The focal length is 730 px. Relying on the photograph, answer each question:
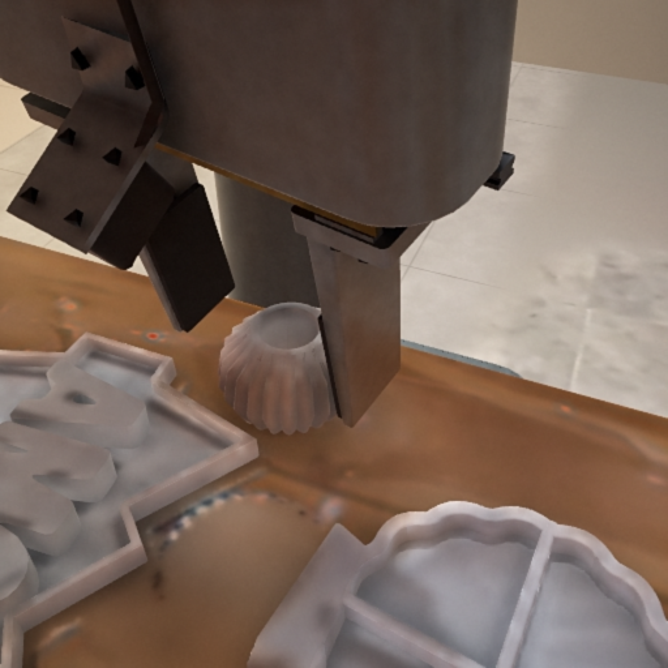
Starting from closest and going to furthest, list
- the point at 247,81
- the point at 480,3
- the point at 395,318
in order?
the point at 480,3
the point at 247,81
the point at 395,318

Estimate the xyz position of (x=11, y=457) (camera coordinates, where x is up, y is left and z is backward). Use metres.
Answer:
(-0.041, 0.108, -0.245)

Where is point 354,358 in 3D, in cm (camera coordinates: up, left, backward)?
(-0.7, -0.6, -21.6)

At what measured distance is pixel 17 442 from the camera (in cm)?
24.9

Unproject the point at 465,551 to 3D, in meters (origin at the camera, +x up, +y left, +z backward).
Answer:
(-0.067, -0.041, -0.226)

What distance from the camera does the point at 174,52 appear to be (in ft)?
0.484

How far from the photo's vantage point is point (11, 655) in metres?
0.203

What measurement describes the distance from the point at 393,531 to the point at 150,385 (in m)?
0.118

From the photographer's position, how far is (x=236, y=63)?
138mm

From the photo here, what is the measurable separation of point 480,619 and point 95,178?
15.8 centimetres

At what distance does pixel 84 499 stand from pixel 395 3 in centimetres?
19.5

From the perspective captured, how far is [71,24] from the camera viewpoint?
16.0 cm

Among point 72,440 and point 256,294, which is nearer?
point 72,440

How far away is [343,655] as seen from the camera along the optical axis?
20.3 cm

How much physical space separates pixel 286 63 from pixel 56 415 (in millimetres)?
175

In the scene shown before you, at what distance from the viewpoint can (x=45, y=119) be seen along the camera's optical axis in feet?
0.704

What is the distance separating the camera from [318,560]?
0.215 metres

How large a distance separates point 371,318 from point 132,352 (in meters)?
0.123

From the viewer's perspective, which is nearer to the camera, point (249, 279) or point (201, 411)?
point (201, 411)

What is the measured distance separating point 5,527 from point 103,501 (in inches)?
1.23

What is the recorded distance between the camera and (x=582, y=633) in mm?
206

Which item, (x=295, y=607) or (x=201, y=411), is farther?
(x=201, y=411)

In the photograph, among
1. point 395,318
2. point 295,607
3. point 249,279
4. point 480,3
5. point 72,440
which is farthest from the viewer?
point 249,279
